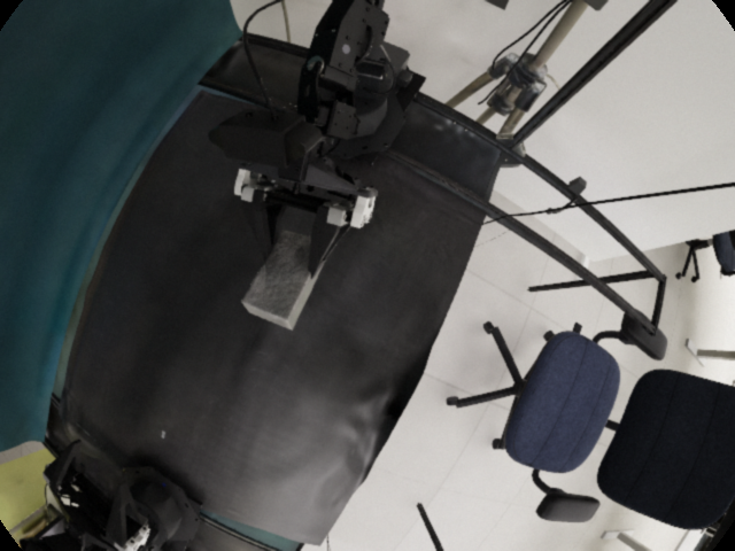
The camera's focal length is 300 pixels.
the white sponge located at (281, 278) compared to the surface at (296, 472), nearer	the white sponge located at (281, 278)
the surface at (211, 466) depth value	46.6 centimeters
estimated 3D distance, the white sponge located at (281, 278) to the surface at (211, 466)	45.8 centimeters
